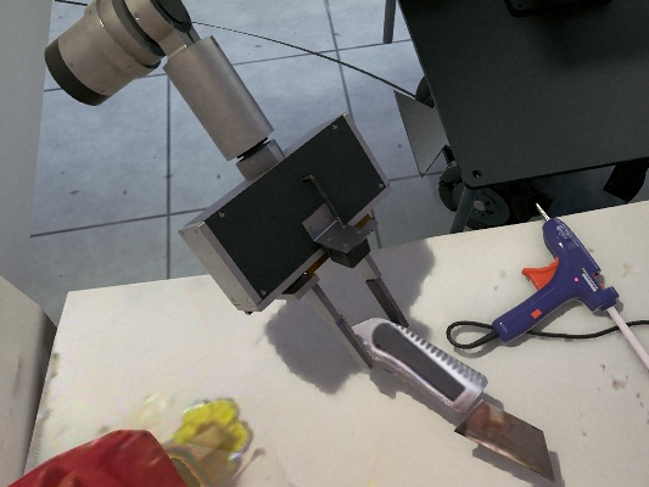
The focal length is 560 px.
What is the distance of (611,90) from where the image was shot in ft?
2.66

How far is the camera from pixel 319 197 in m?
0.44

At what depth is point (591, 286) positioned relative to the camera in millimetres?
534

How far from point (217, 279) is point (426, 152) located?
0.66 m

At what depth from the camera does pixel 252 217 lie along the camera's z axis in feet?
1.33

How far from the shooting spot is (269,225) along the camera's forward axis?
0.41 m

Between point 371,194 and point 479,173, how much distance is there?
1.109ft

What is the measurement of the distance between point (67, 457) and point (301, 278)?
0.727 ft

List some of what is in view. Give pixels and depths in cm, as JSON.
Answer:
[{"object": "yellow decoration", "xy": [218, 425], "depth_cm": 49.3}, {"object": "silver utility knife", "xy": [421, 365], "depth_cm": 47.3}, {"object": "black glue gun cord", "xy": [479, 342], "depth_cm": 51.9}, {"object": "blue hot glue gun", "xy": [578, 284], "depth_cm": 53.7}]

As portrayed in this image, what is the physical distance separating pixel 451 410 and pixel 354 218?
178 mm

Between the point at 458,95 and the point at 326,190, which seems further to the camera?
the point at 458,95

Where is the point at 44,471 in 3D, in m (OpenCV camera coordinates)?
(-0.207, 0.168, 0.419)

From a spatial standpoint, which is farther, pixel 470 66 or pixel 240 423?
pixel 470 66

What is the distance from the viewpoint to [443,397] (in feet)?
1.52

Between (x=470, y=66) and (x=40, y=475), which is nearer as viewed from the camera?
(x=40, y=475)

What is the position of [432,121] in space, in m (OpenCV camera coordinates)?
(0.199, -0.224, 1.028)

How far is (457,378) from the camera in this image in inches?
18.47

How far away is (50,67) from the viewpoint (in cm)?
40.7
